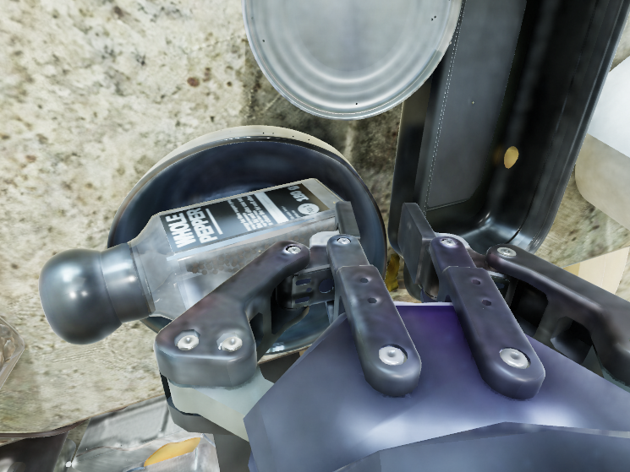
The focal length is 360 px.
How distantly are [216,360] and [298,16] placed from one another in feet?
0.367

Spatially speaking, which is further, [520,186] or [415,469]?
[520,186]

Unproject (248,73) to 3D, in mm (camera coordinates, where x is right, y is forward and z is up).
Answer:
(-43, 229, 105)

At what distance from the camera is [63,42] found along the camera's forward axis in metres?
0.206

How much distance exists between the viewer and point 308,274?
0.120m

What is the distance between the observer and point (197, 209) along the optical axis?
22.1cm

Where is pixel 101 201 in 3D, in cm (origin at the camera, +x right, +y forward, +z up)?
(-15.9, 26.7, 2.6)

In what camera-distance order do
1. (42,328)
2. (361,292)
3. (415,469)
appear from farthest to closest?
(42,328)
(361,292)
(415,469)

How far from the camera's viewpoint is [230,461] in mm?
432

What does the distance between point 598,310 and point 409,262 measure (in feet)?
0.222

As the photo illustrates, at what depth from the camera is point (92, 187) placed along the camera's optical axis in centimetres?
26.0

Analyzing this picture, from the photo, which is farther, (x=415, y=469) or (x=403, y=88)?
(x=403, y=88)

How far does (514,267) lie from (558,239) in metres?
0.304

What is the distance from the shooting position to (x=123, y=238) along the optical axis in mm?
223

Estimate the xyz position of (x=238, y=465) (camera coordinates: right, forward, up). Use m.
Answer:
(-0.091, 0.429, -0.274)

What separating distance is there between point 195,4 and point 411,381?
0.227 meters

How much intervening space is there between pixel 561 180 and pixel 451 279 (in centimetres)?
20.9

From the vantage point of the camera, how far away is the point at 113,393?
0.405 meters

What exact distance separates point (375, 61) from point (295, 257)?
0.262ft

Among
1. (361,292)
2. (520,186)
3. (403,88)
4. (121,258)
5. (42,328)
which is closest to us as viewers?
(361,292)

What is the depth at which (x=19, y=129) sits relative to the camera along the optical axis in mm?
230

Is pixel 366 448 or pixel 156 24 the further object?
pixel 156 24

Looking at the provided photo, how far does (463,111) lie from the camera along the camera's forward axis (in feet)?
0.727
